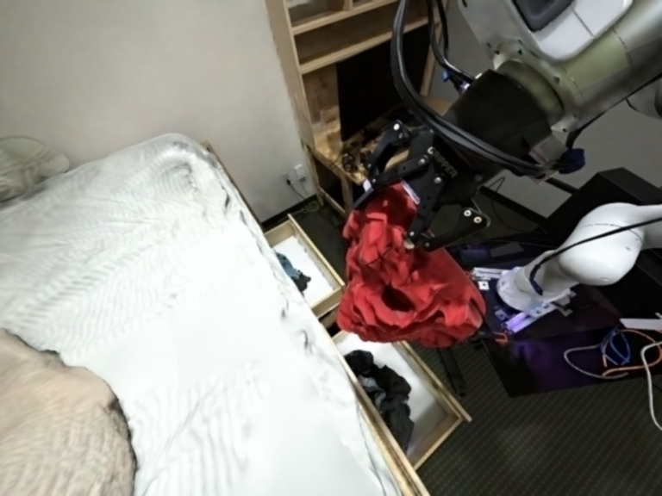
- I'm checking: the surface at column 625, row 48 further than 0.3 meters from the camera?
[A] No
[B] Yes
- [A]
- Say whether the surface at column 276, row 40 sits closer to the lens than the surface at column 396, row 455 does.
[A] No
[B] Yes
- [A]
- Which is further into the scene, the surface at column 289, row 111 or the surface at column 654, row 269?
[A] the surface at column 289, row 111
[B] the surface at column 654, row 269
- [A]
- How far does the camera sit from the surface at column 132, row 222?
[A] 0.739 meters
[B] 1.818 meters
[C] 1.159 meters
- [A]
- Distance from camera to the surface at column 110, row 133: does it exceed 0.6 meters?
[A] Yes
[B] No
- [A]
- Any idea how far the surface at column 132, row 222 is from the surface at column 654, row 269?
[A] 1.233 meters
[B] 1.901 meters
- [B]
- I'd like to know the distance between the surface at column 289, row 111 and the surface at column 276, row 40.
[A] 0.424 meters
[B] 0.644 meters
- [A]
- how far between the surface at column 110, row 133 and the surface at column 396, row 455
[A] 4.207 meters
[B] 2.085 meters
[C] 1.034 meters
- [B]
